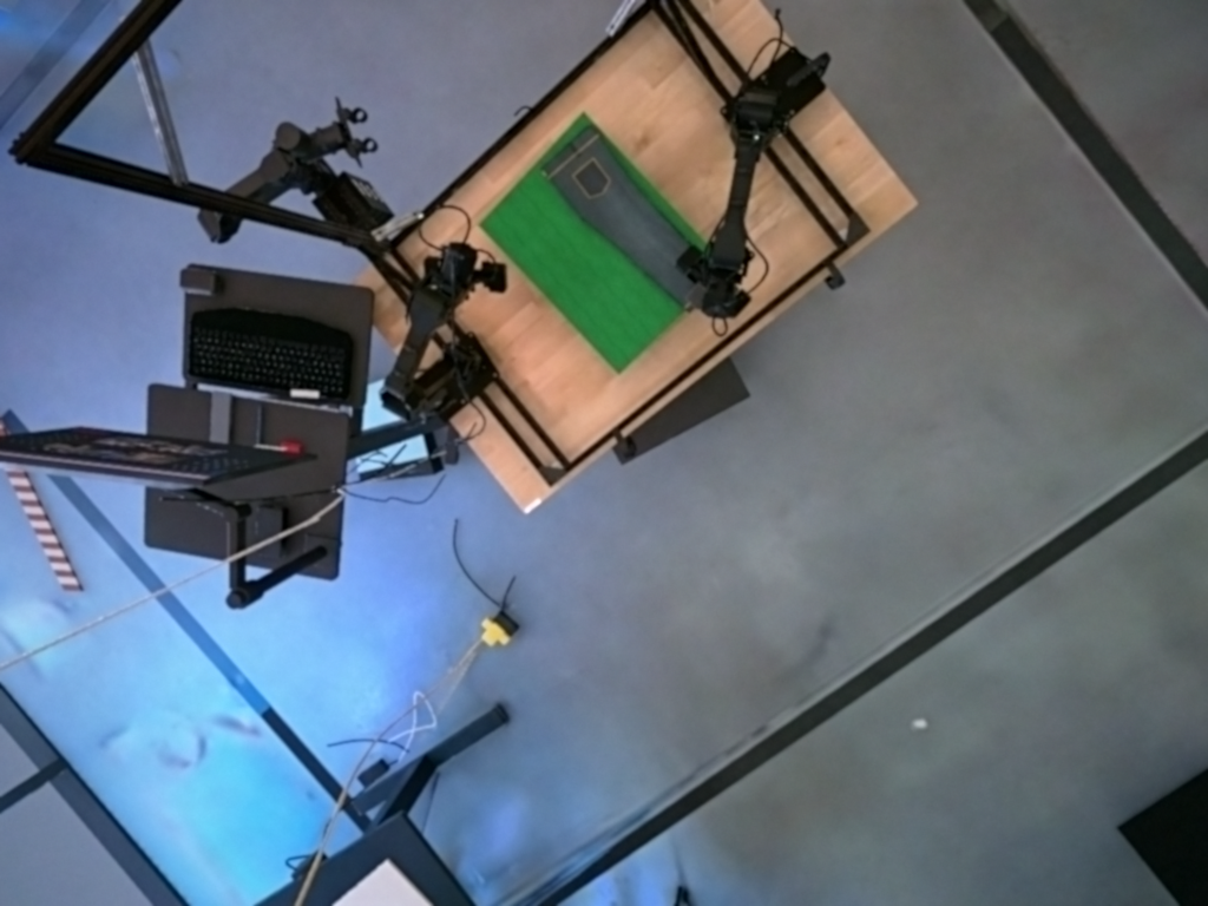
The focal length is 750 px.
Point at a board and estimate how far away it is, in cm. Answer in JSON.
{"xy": [589, 286], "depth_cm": 179.3}
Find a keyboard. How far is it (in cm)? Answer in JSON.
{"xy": [312, 350], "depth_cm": 193.9}
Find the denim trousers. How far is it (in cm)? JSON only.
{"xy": [604, 209], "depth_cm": 175.1}
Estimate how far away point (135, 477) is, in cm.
143.9
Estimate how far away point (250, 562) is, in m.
1.971
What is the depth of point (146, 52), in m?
0.903
